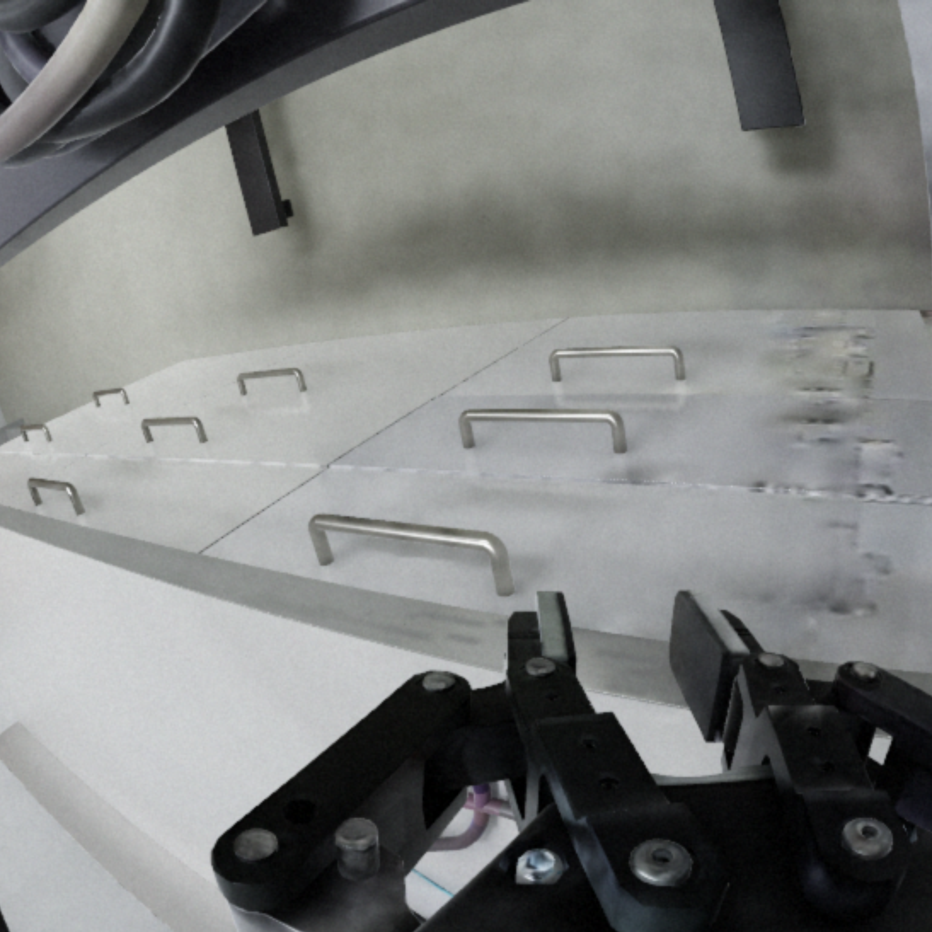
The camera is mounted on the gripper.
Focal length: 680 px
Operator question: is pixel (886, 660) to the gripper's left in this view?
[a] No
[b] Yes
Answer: [a] No
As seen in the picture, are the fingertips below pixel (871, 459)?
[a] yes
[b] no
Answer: [a] yes
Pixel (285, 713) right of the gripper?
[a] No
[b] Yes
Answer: [a] No
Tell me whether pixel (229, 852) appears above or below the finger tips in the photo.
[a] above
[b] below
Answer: [b] below
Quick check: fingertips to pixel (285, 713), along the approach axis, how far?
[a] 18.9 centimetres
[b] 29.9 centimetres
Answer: [a] 18.9 centimetres
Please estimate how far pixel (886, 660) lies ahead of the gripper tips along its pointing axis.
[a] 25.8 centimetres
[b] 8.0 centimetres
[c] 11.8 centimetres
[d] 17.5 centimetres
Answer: [b] 8.0 centimetres
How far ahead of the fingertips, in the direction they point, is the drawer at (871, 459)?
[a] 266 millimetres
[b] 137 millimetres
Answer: [a] 266 millimetres
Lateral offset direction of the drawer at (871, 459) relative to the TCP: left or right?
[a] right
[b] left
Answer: [a] right
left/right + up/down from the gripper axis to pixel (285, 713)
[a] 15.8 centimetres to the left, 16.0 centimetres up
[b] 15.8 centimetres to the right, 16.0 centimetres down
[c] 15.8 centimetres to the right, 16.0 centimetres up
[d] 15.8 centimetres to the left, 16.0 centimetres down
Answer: [d] 15.8 centimetres to the left, 16.0 centimetres down
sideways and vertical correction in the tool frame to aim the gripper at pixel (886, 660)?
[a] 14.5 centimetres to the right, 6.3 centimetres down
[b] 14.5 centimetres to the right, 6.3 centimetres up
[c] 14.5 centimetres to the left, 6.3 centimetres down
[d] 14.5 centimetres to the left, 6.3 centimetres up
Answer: [a] 14.5 centimetres to the right, 6.3 centimetres down
